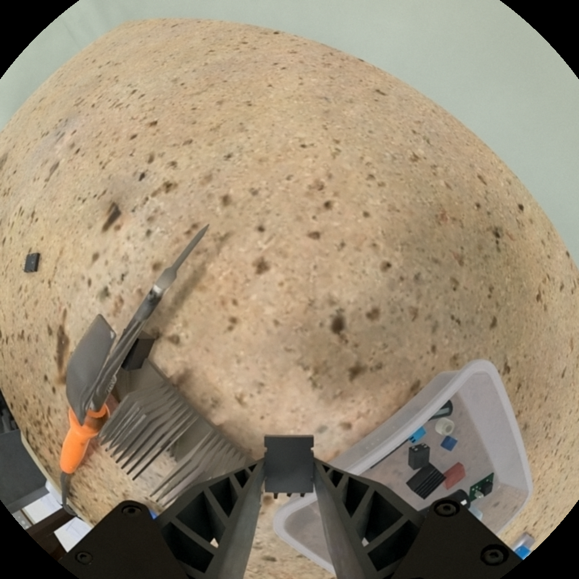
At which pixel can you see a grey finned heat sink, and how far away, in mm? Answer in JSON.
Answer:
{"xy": [151, 415], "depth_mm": 108}

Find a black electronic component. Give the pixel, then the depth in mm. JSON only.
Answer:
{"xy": [417, 460], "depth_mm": 125}

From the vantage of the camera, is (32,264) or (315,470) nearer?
(315,470)

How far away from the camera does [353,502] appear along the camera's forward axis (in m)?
0.057

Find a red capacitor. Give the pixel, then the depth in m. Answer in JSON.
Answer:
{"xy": [455, 472], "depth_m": 0.124}

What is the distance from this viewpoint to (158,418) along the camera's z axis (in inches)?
4.11

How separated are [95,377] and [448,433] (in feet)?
0.755

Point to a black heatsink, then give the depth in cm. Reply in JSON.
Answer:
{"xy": [424, 478], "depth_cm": 12.1}

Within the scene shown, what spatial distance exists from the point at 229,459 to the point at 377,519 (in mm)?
102

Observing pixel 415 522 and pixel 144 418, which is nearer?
pixel 415 522

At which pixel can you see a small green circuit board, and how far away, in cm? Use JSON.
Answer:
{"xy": [478, 492], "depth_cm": 12.1}

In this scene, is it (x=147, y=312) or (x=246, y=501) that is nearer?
(x=246, y=501)

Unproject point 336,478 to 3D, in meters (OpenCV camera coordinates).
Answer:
(0.016, 0.066, 0.068)

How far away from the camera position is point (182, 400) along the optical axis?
5.52 inches

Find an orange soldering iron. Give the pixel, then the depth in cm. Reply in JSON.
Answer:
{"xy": [153, 298], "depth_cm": 12.5}

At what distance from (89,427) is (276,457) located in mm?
129

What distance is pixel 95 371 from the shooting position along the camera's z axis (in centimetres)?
10.3

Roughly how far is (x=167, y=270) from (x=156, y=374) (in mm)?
72

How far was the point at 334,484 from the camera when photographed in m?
0.068

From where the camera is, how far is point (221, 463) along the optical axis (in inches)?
4.75

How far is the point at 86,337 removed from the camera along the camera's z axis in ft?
0.349

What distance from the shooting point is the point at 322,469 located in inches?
2.77

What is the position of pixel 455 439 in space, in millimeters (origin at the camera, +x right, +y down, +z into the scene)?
(124, 112, 131)
